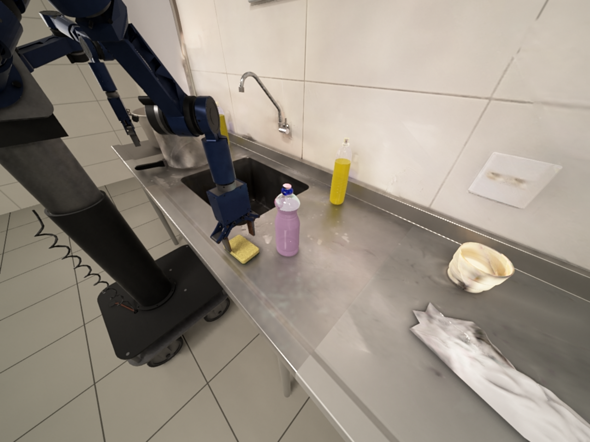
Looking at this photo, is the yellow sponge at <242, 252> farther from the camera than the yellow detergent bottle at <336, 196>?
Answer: no
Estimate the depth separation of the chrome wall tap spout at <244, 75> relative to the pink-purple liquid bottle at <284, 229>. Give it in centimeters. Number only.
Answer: 21.9
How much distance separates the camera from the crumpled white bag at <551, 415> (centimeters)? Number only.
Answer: 28.7
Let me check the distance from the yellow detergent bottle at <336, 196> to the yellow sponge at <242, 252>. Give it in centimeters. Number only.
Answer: 40.8
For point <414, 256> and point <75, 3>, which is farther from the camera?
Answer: point <414, 256>
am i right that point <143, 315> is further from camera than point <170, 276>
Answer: no
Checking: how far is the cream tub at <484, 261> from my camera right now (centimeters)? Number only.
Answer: 50.1
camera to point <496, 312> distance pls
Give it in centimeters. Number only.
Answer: 44.7
